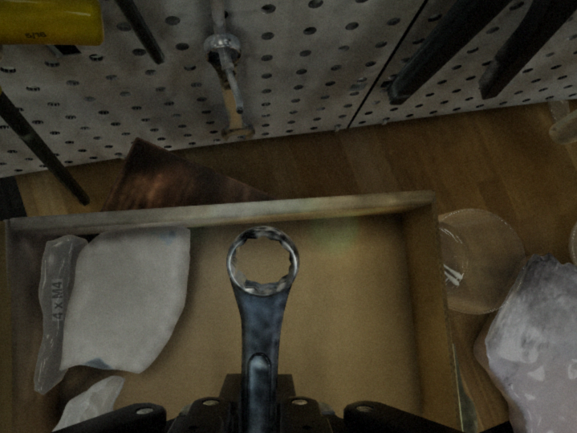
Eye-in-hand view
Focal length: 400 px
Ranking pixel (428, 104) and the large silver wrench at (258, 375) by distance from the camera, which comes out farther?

Pixel (428, 104)

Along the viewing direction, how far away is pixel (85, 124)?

31.4 cm

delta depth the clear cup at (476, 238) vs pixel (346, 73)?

9.1 cm

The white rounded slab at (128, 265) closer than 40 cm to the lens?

Yes

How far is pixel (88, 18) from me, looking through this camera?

15.9 cm

